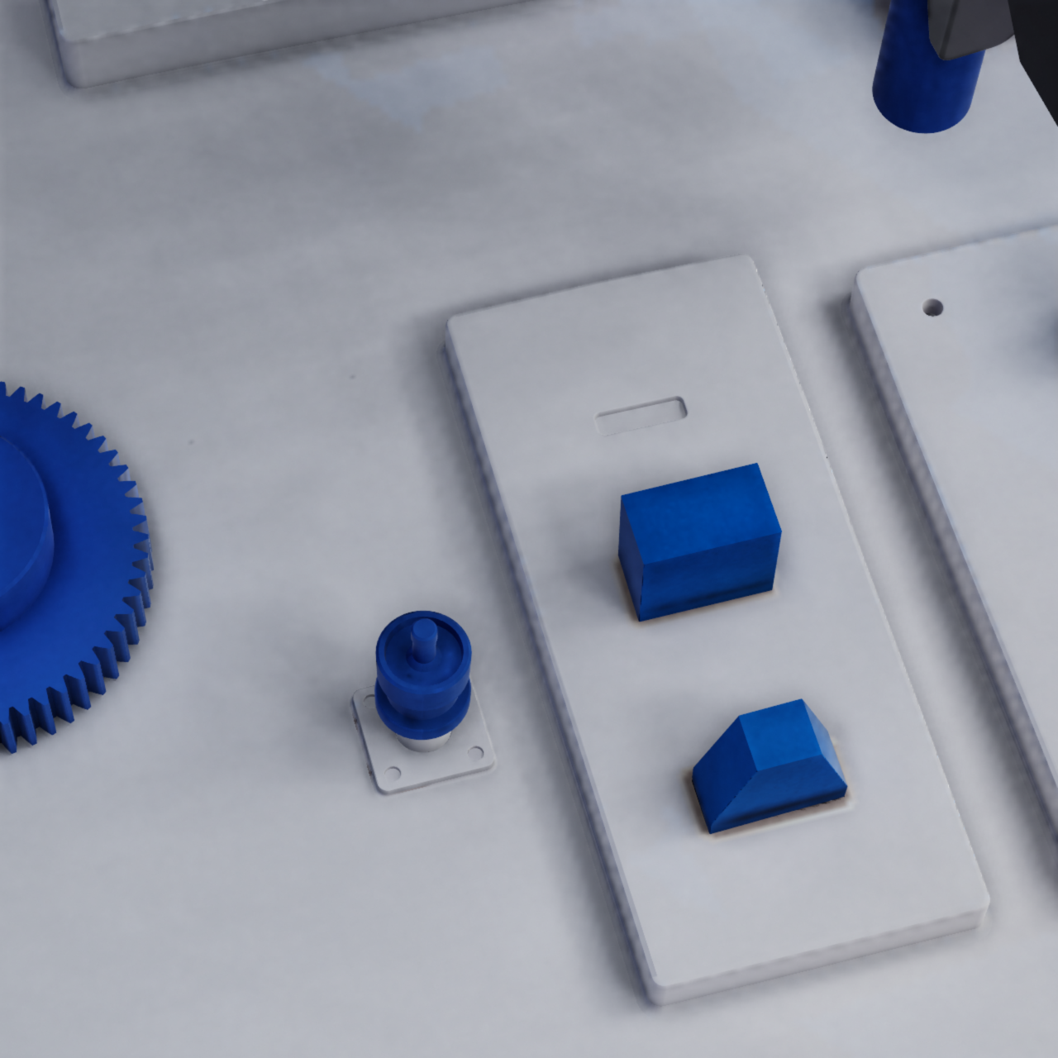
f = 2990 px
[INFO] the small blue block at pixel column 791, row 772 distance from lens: 416 millimetres
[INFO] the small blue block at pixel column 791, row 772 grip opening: 21 millimetres
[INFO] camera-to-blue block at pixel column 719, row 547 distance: 430 millimetres
